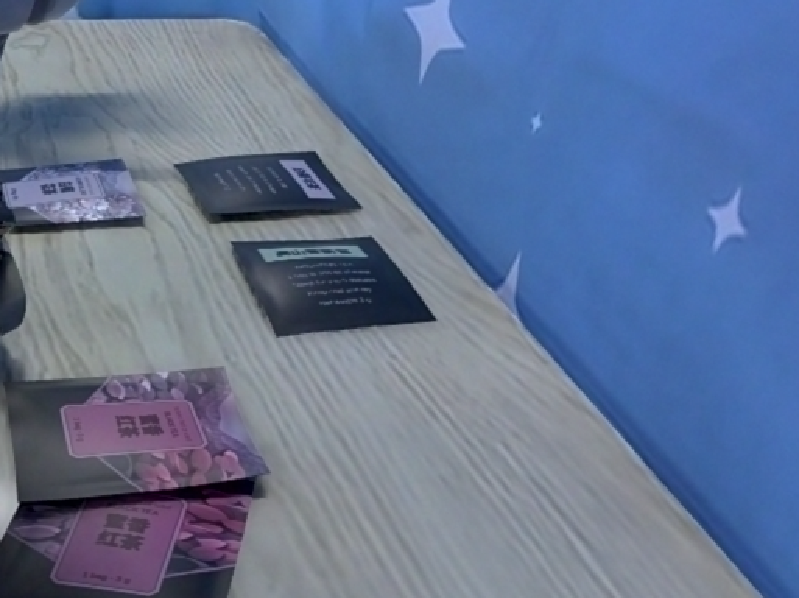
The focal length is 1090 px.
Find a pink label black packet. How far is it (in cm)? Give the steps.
Location: (159, 408)
Endpoints: (12, 442), (242, 423)
Size in pixels = sqrt((242 - 12)^2 + (442 - 423)^2) = 231 px
Real size: about 8.7 cm
Depth = focal length * real size / size in pixels = 1090 * 8.7 / 231 = 41.1 cm
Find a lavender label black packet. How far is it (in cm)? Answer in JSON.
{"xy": [55, 186], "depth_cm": 59.0}
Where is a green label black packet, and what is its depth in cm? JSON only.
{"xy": [296, 276], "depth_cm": 52.9}
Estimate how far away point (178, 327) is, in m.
0.495
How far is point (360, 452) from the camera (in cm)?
43.1
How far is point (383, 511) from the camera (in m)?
0.403
